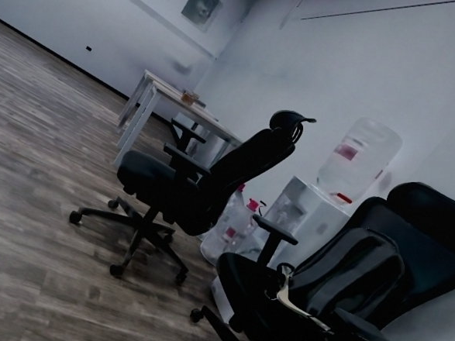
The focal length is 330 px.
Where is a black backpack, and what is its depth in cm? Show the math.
Location: (356, 270)
Edges: (322, 250), (373, 310)
Span in pixels = sqrt((373 - 322)**2 + (310 - 250)**2) = 79 px
Physical span ~ 32.6 cm
Depth = focal length * physical span / span in pixels = 330 * 32.6 / 79 = 136.2 cm
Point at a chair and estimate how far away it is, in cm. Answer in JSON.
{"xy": [211, 193], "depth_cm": 179.7}
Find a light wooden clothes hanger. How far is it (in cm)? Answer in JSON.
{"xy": [282, 294], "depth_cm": 128.6}
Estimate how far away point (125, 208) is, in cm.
195.8
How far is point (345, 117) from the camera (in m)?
2.194
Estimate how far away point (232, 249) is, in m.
2.218
